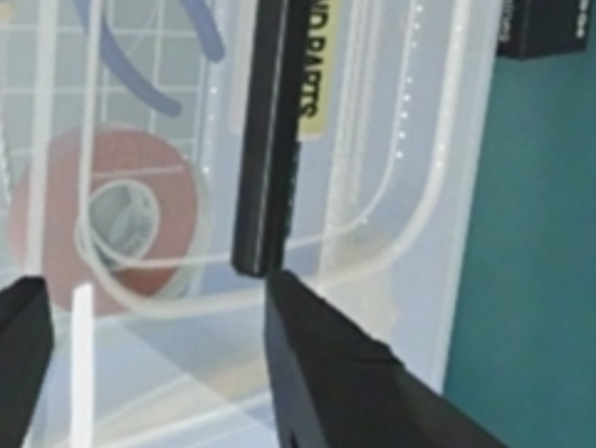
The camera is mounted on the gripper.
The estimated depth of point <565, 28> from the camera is 391 mm.
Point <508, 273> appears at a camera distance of 508 mm.
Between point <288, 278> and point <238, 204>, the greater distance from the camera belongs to point <238, 204>.
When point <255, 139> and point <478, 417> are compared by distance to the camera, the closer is point <255, 139>.
